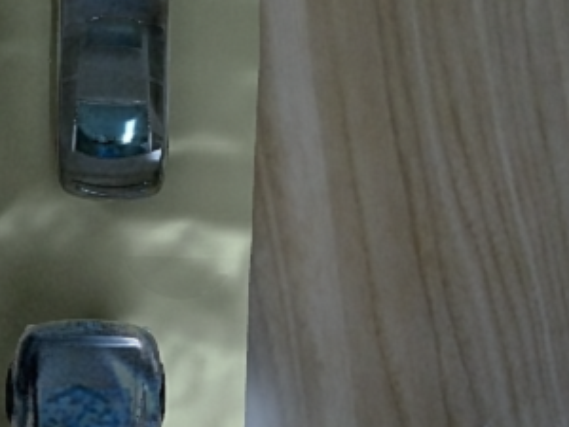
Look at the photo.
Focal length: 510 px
Q: farther from camera: the yellow-beige sheet @ x=143, y=270 than the blue grey toy car @ x=107, y=380? Write 1 for yes and 0 for no.
A: 1
Q: Estimate how far the blue grey toy car @ x=107, y=380 lies from point x=340, y=76 in the physical scene. Round it.
A: About 5 inches
Q: Which has more distance from the camera: point x=109, y=420 or point x=522, y=336?
A: Point x=522, y=336
